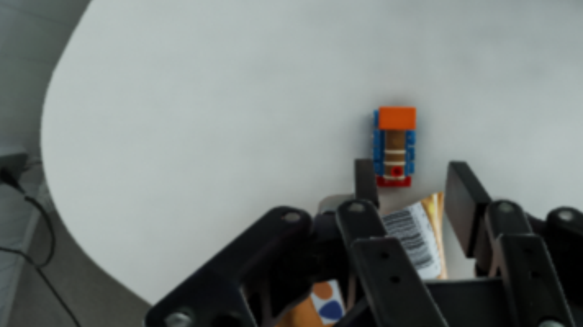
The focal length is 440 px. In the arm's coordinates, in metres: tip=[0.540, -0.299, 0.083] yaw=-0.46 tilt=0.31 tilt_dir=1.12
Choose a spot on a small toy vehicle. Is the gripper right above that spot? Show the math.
Small toy vehicle: at (395, 167)
Spot straight below the gripper: (402, 176)
Offset right in the picture: about -0.004 m
Offset up in the picture: about 0.005 m
Picture right, in the arm's axes = (cos(yaw), sin(yaw)) = (cos(-0.46), sin(-0.46)) = (0.896, -0.444)
Picture up, in the arm's axes = (-sin(yaw), cos(yaw)) = (0.444, 0.896)
Move = offset right * picture right + offset up * picture up = -0.004 * (0.896, -0.444) + 0.005 * (0.444, 0.896) = (-0.001, 0.006) m
New position = tip + move = (0.540, -0.299) + (-0.001, 0.006) = (0.539, -0.293) m
Length of the move = sqrt((-0.001)^2 + 0.006^2) = 0.006 m
Lined up (within 0.02 m)? 0.006 < 0.02, so yes
